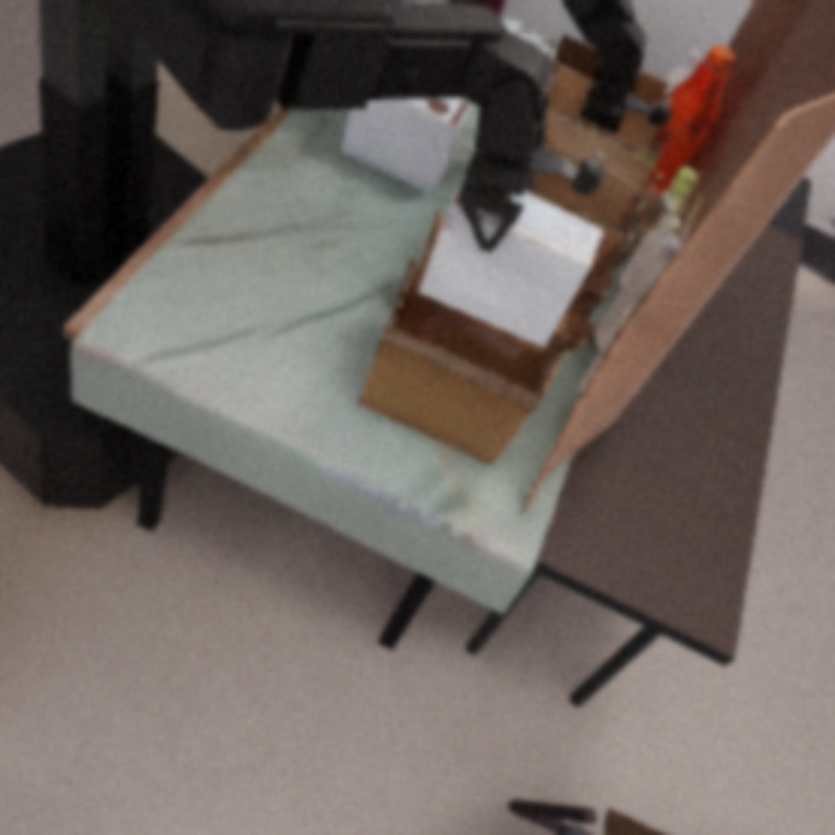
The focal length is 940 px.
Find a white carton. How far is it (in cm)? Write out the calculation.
Location: (546, 273)
Edge pixels: (441, 228), (577, 289)
Span in the image = sqrt((577 - 441)^2 + (289 - 228)^2) = 149 px
Physical span ≈ 16.5 cm
Depth = focal length * physical span / span in the image = 940 * 16.5 / 149 = 104.1 cm
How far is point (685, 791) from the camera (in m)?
1.664
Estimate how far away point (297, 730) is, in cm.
151.3
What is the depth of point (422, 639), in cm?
167.5
